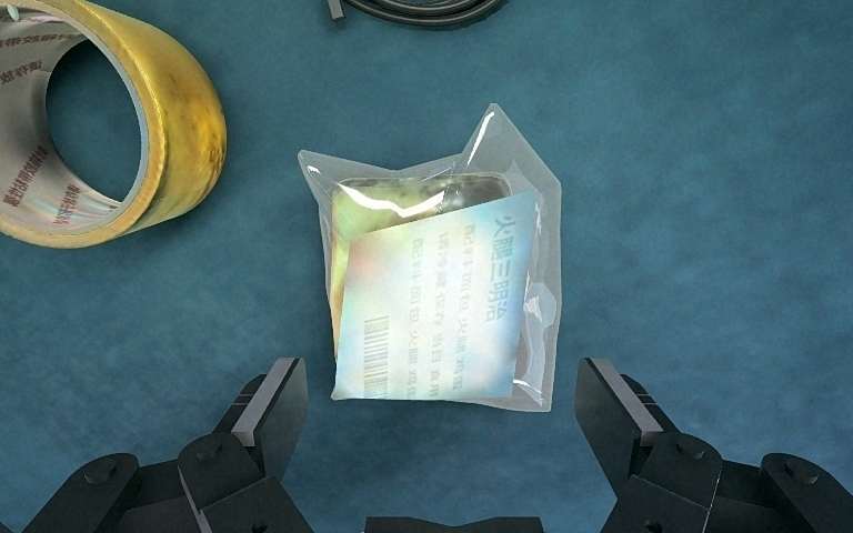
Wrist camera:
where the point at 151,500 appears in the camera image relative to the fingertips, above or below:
below
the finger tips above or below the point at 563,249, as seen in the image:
below
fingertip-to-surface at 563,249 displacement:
right by 6.5 cm, up by 1.9 cm, forward by 8.8 cm
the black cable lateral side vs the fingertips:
left
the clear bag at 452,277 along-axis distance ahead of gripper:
4.0 cm
